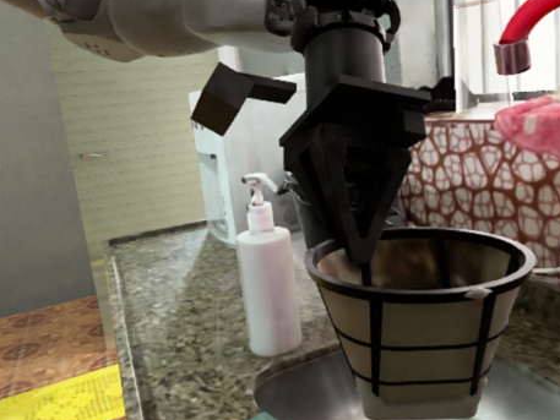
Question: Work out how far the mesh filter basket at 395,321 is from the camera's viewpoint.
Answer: 21.5 centimeters

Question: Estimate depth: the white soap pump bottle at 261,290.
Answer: 62.0 centimeters

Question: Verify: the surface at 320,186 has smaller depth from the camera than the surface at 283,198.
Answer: yes

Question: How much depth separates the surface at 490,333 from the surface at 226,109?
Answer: 5.5 centimeters

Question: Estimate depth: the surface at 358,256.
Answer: 29.5 centimeters

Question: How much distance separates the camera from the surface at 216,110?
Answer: 28.6 centimeters

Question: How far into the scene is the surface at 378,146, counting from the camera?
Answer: 29.7 centimeters

